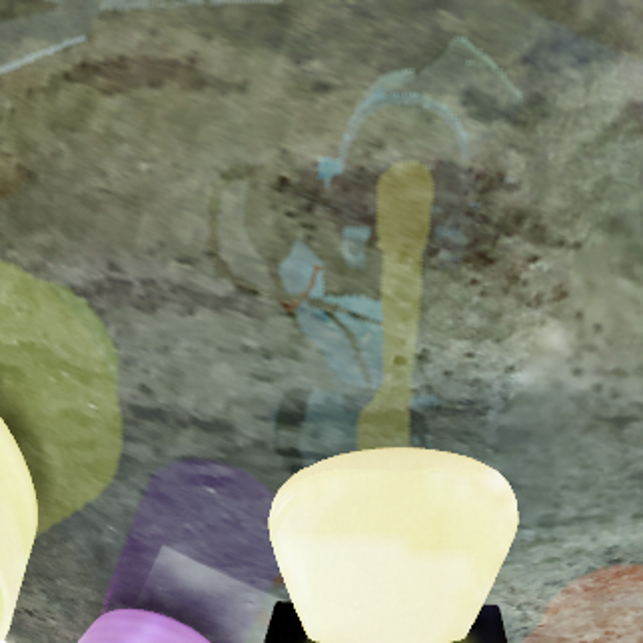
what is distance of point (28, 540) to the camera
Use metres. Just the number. 0.181
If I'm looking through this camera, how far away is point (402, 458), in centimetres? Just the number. 4.7
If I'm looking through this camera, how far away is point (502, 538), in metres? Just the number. 0.051
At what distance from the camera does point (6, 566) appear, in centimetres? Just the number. 15.6
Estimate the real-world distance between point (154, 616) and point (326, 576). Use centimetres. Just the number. 18.0
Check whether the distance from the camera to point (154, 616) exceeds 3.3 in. yes
